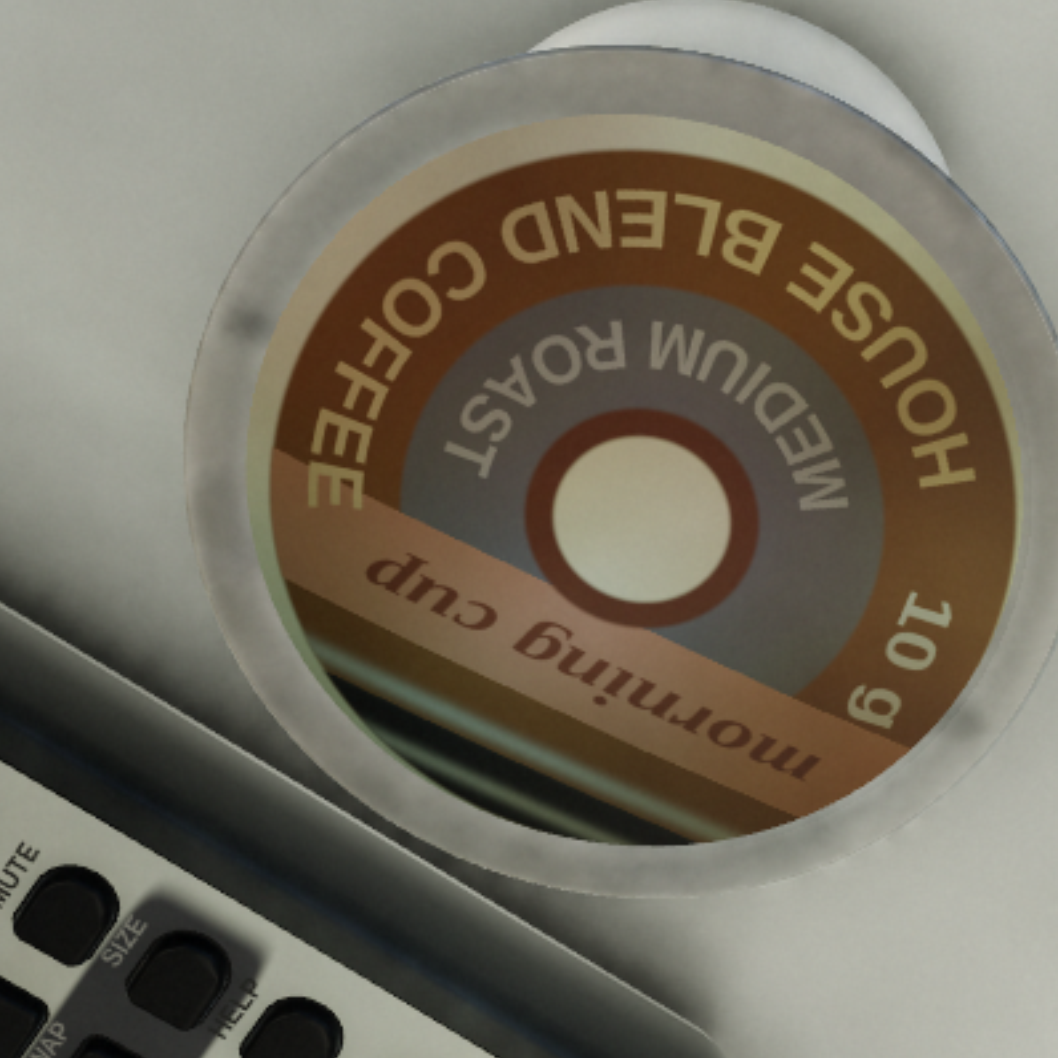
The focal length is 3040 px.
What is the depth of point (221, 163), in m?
0.203
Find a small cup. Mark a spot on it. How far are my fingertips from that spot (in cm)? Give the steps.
Where the fingertips would meet: at (750, 981), depth: about 12.2 cm
Small cup: at (596, 333), depth: about 15.7 cm
Forward = object depth - fingertip depth = 15.7 - 12.2 = 3.5 cm
Right of the fingertips: about -1.0 cm
Down from the fingertips: about -2.5 cm
Distance = sqrt(forward^2 + right^2 + down^2) = sqrt(3.5^2 + (-1.0)^2 + (-2.5)^2) = 4.4 cm
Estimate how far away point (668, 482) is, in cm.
15.9
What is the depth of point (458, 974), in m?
0.201
